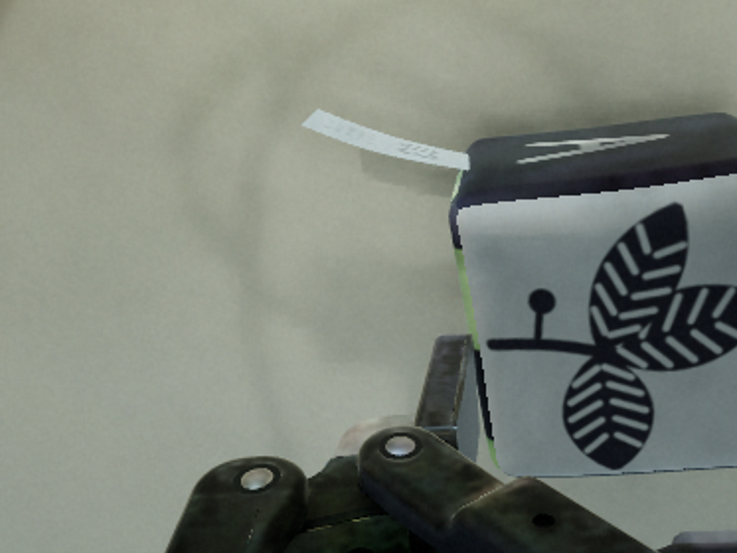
<question>Could you estimate how far the patterned cube at pixel (575, 311) is from the camera?
Options: 7.2 inches | 11.1 inches</question>
<answer>7.2 inches</answer>
<question>the spot at pixel (344, 484) further than 3.1 inches from cam
Options: Yes | No</question>
<answer>Yes</answer>
<question>Camera-to-spot at pixel (692, 26) range?
Options: 4.5 inches | 9.0 inches | 2.2 inches</question>
<answer>9.0 inches</answer>
<question>depth of the spot at pixel (283, 48)
Options: 9.9 inches | 6.2 inches</question>
<answer>9.9 inches</answer>
<question>What's the length of the vector from the spot at pixel (283, 48) to the patterned cube at pixel (575, 311)?
Options: 7.4 inches | 5.0 inches</question>
<answer>5.0 inches</answer>
<question>whether the spot at pixel (504, 528) is farther from the viewer than the spot at pixel (658, 437)
Options: Yes | No</question>
<answer>No</answer>
